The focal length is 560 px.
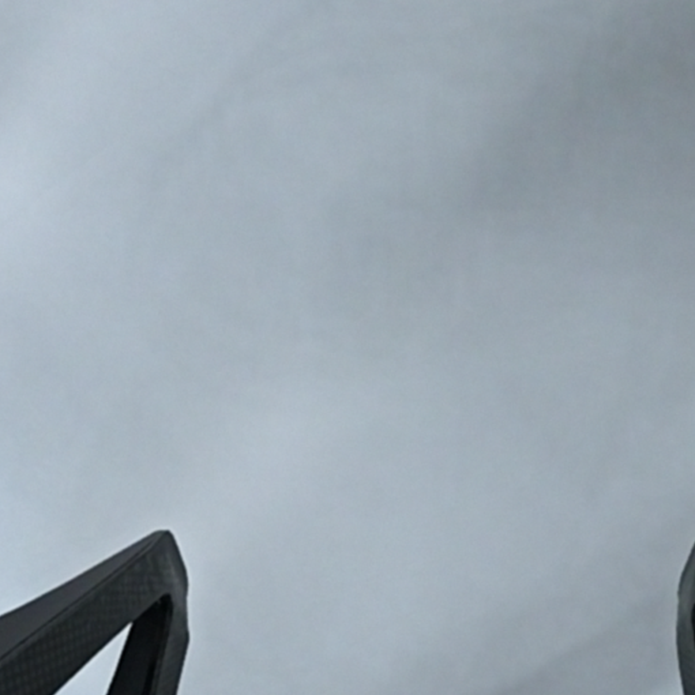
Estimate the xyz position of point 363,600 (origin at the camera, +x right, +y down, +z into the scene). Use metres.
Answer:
(0.006, 0.130, 0.271)

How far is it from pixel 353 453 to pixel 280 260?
0.089 metres

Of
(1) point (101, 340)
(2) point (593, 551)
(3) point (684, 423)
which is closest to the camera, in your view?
(3) point (684, 423)

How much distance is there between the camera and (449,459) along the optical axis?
0.236 metres

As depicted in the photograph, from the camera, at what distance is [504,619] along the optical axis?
0.837 feet

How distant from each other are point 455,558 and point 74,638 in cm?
21.6

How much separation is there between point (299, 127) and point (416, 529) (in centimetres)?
18.3

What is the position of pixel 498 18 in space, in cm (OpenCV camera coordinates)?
(5.0, -12.5, 18.2)

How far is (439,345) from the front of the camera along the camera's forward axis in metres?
0.223

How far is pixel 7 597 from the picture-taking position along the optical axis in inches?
14.19

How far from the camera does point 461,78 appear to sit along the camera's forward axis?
0.192 metres

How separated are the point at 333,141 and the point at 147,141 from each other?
0.084m

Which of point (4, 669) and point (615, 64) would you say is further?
point (615, 64)

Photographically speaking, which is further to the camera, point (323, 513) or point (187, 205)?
point (323, 513)

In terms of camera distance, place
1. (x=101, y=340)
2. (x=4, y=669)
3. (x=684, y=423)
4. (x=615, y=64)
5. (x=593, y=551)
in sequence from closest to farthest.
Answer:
1. (x=4, y=669)
2. (x=615, y=64)
3. (x=684, y=423)
4. (x=593, y=551)
5. (x=101, y=340)

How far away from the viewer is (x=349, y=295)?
8.91 inches

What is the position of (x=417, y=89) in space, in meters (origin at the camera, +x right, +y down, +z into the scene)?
(0.023, -0.098, 0.197)

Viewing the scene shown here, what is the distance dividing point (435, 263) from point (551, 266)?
4.4 cm

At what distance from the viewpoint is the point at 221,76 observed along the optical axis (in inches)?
8.37

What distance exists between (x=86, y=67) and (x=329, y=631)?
315 millimetres

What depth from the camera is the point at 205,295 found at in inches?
9.52

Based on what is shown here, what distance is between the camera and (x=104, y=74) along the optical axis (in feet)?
0.733
